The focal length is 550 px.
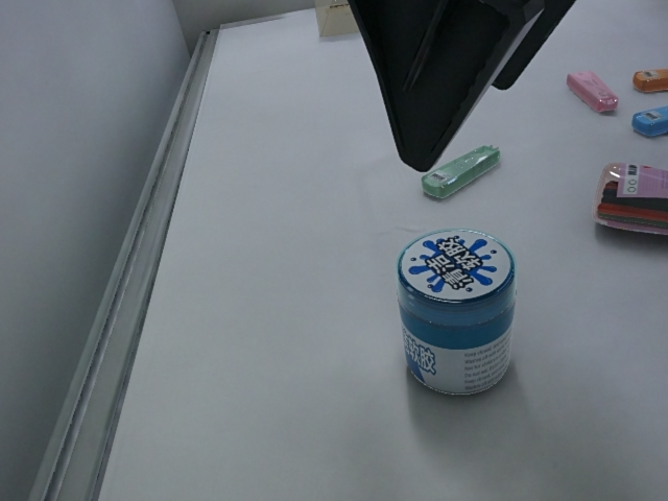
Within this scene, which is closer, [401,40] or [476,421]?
[401,40]

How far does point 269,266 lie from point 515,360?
204 mm

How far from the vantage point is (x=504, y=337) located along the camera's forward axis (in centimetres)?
30.4

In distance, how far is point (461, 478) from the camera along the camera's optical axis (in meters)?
0.285

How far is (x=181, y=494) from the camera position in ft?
0.989

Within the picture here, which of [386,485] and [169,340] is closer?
[386,485]

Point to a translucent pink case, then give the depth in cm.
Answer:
[594, 90], 57.7 cm

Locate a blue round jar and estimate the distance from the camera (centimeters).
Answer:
[472, 357], 30.1 centimeters

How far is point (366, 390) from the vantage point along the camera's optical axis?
33.7cm

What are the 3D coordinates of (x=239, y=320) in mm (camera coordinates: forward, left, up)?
(403, 69, -52)

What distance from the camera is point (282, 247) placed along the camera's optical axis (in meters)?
0.465

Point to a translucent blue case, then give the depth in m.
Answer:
[650,124], 0.508 m

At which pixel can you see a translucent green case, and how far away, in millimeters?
(449, 172), 495 millimeters

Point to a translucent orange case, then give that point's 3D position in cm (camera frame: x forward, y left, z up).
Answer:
[654,78], at (57.6, -33.6, 18.0)

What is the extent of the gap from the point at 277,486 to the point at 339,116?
0.459m

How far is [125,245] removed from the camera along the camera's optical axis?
20.67 inches

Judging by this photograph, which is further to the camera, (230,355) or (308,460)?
(230,355)

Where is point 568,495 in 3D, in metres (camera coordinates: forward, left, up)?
(0.270, -0.115, -0.120)

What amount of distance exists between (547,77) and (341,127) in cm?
25.3

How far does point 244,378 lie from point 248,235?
0.161 m

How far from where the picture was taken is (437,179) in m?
0.487

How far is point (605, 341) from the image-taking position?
0.339 metres
